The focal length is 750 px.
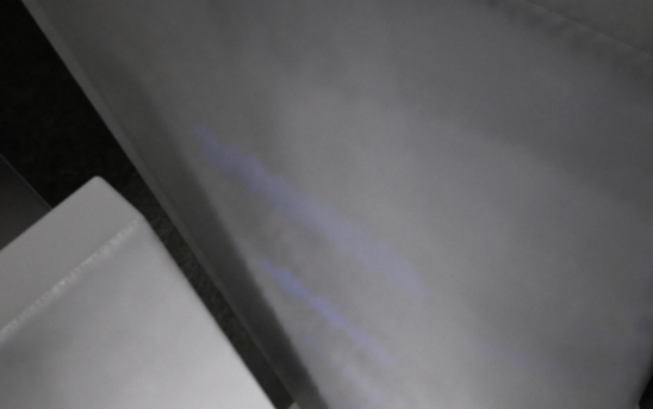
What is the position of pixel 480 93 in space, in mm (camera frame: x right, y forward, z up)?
(14, 67, 10)

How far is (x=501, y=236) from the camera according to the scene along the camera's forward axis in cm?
8.4

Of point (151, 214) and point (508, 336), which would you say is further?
point (151, 214)

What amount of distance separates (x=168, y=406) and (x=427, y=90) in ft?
0.46

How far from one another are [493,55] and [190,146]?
0.12 m

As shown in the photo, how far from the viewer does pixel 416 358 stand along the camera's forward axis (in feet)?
0.50

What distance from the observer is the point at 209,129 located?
14.7 centimetres

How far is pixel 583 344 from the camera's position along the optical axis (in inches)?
3.47

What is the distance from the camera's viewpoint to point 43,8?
183 millimetres

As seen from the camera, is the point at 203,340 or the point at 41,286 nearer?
the point at 41,286

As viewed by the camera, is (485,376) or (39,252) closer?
(485,376)

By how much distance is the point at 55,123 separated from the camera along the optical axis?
1014mm

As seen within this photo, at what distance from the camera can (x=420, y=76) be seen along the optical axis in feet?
0.24

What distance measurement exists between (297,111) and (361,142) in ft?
0.04

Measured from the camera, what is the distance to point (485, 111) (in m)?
0.07

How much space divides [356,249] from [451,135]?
0.06 m

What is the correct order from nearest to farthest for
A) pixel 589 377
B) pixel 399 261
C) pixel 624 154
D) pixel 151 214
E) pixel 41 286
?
pixel 624 154 → pixel 589 377 → pixel 399 261 → pixel 41 286 → pixel 151 214

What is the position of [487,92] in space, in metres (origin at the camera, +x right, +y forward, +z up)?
(0.014, 0.066, 0.010)

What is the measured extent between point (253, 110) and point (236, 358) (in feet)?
0.32

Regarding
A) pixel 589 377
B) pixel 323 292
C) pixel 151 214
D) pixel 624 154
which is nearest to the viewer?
pixel 624 154

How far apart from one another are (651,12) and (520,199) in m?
0.03

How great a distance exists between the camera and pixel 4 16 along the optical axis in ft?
2.92

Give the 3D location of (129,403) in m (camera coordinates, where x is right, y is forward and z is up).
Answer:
(-0.046, 0.176, -0.046)
